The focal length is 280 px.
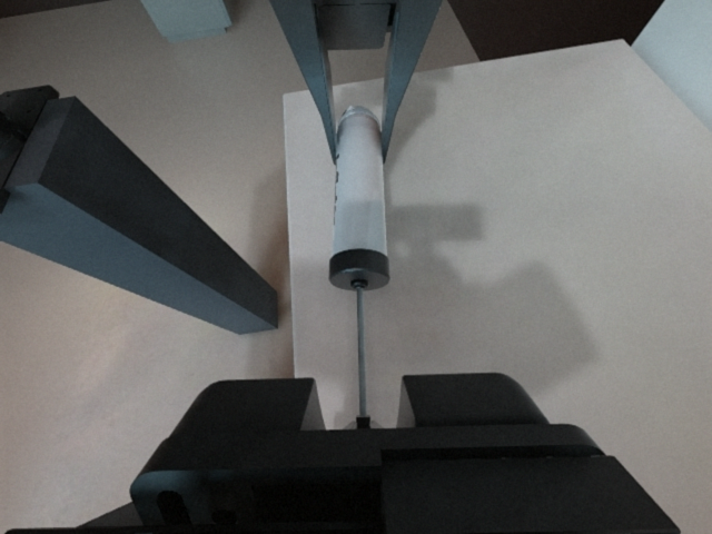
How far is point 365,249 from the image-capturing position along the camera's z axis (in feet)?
0.511

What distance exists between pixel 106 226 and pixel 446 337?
1.438 ft

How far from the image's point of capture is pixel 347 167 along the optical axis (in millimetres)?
184

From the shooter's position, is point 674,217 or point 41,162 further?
point 41,162

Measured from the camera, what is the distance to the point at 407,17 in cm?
13.3

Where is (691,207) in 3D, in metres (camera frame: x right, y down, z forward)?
(0.267, -0.047, 0.220)

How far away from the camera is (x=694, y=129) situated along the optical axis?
0.251 metres

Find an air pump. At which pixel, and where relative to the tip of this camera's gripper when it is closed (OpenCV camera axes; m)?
(362,159), offset (0.001, -0.156, 0.040)

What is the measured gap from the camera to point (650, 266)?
0.203 m

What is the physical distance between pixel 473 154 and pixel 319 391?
0.243 meters

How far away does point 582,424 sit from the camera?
0.167 m

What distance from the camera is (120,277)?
1.609ft

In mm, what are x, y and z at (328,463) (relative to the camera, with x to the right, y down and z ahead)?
(-3, 24, 33)

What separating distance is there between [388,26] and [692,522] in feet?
1.106

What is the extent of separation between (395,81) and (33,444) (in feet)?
4.760

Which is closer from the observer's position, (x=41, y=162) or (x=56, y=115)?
(x=41, y=162)

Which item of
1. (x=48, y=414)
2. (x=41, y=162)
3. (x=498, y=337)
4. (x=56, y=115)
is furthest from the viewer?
(x=48, y=414)

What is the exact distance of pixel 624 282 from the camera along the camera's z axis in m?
0.200
